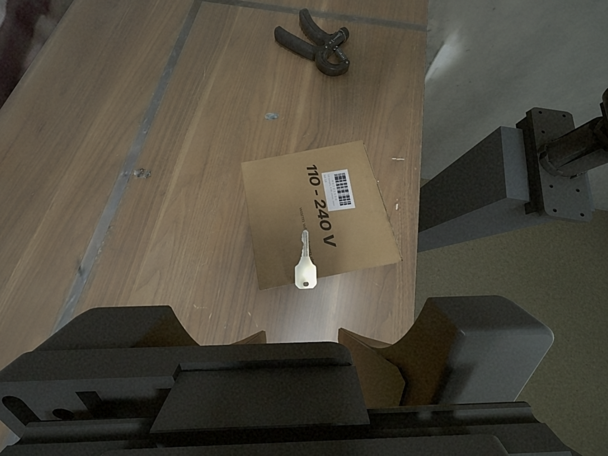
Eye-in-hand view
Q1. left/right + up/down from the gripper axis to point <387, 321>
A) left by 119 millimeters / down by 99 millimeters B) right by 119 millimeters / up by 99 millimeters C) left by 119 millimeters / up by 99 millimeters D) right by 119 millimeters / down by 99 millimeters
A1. D) right by 119 millimeters / down by 99 millimeters

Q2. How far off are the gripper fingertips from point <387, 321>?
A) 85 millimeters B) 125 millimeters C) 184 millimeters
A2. C) 184 millimeters

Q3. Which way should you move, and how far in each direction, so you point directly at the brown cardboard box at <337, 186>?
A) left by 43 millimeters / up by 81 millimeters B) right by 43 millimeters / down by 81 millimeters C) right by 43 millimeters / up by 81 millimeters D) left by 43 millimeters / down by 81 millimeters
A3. C) right by 43 millimeters / up by 81 millimeters

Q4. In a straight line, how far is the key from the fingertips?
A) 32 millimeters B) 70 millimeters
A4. B) 70 millimeters

